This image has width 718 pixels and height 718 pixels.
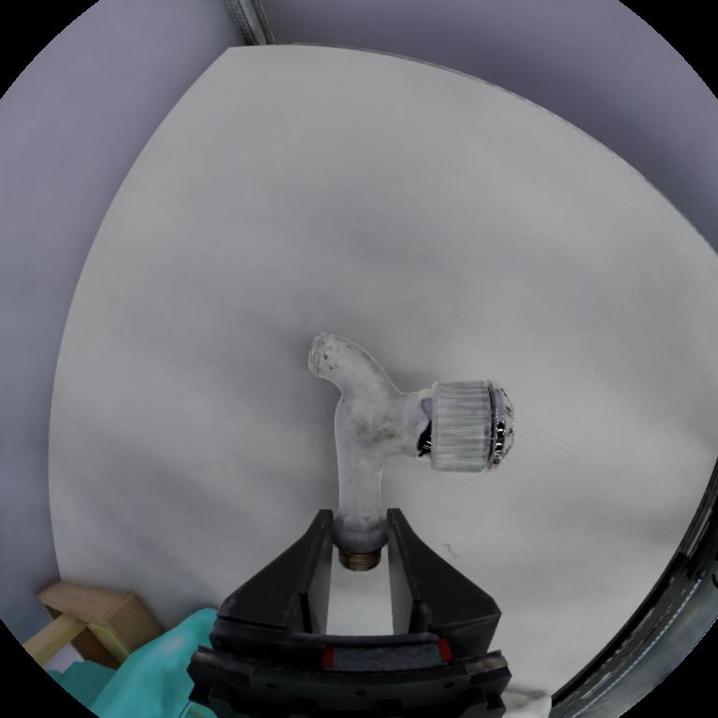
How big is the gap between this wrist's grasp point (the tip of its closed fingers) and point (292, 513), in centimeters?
7.1

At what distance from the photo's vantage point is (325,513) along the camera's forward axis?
0.126 m

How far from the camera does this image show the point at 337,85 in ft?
0.609

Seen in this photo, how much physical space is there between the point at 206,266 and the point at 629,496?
0.383 m

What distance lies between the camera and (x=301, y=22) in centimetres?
18.8

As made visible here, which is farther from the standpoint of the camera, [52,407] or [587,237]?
[52,407]

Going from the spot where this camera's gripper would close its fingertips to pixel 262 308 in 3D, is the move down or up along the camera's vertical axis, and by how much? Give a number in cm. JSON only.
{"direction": "up", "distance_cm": 11.8}

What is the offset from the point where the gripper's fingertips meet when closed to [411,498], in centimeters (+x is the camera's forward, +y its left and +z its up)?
(4.6, -3.3, -0.3)

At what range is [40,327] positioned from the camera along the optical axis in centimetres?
17.7

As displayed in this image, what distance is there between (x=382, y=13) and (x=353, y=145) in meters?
0.192

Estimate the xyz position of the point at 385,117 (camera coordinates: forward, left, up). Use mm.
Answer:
(183, -20, 186)

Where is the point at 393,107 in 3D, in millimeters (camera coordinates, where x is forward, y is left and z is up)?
(182, -27, 198)

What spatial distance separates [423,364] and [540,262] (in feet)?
0.359

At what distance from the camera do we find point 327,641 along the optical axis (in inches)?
2.04

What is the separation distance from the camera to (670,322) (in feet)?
0.543

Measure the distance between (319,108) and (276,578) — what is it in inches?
11.48

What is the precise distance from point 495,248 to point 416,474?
0.507 ft

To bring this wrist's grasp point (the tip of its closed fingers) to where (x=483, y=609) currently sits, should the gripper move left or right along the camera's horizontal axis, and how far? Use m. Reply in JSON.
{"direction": "right", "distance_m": 0.034}

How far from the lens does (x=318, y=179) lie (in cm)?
18.5

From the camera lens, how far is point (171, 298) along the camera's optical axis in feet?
0.628

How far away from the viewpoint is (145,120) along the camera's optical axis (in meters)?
0.184

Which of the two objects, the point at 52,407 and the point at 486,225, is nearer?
the point at 486,225

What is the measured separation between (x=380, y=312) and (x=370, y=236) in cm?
5.0

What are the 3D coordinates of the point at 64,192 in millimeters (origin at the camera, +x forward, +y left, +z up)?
(147, 257, 146)

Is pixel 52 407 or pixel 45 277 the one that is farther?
pixel 52 407
